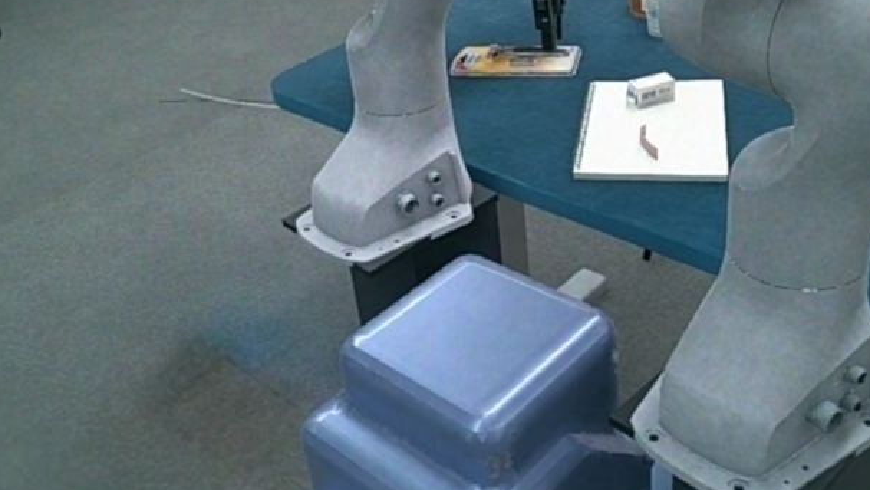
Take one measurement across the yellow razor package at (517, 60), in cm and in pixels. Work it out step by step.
Actual size ≈ 19.5 cm
Edge pixels: (455, 59), (578, 61)
Size in pixels = √((578 − 455)² + (61 − 59)²) = 123 px
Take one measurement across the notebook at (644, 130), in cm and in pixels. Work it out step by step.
Actual size ≈ 18.5 cm
Edge pixels: (578, 130), (725, 130)
Size in pixels = 725 − 578 = 147 px
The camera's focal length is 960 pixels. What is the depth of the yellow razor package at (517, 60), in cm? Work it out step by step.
Depth = focal length × actual size / size in pixels = 960 × 19.5 / 123 = 152.2 cm
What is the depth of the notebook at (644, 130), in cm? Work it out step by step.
Depth = focal length × actual size / size in pixels = 960 × 18.5 / 147 = 120.8 cm
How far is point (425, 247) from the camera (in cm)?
113.1
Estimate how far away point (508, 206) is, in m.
1.795
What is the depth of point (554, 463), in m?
0.873
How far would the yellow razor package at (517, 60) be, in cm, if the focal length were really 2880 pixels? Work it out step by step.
Depth = focal length × actual size / size in pixels = 2880 × 19.5 / 123 = 456.6 cm
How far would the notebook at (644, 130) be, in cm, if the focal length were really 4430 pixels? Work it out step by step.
Depth = focal length × actual size / size in pixels = 4430 × 18.5 / 147 = 557.5 cm
